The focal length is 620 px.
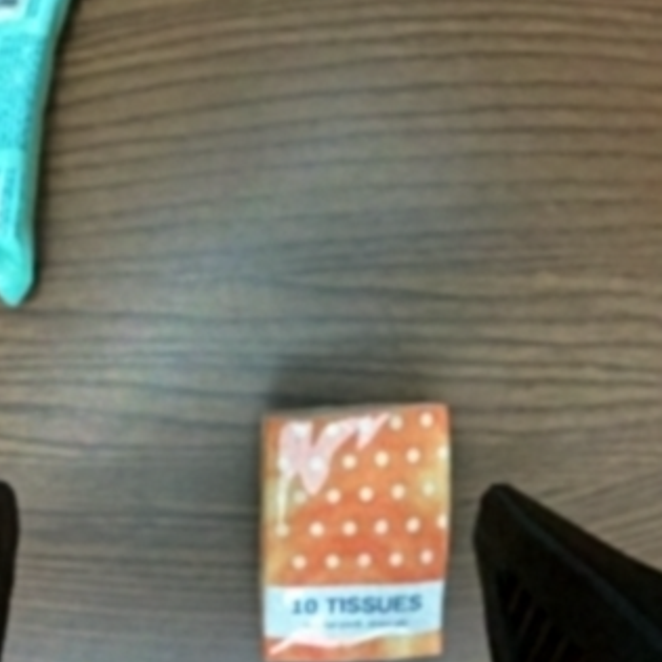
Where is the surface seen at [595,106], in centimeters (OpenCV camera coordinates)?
(9.9, -8.1, 20.4)

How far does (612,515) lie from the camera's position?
19.9 centimetres

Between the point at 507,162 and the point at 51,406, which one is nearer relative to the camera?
the point at 51,406

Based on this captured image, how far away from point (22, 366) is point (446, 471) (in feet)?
0.431

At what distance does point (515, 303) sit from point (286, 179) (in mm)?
84

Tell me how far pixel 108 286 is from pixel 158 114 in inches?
2.28

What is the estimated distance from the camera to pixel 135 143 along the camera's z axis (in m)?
0.183

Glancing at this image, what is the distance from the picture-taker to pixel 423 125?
0.639ft

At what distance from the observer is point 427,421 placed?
6.44 inches

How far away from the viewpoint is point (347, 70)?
0.192 metres

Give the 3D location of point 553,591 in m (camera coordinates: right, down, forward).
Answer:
(0.028, 0.032, 0.069)

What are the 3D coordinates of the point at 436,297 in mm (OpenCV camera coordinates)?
(33, -10, 193)

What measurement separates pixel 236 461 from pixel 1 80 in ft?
0.451

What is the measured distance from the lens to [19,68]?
15.8 cm

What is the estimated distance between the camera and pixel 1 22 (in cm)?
15.8

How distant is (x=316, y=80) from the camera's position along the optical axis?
0.191 meters

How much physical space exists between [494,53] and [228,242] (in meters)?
0.116

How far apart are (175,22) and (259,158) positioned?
5.8 centimetres

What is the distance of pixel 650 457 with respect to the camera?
0.201 m
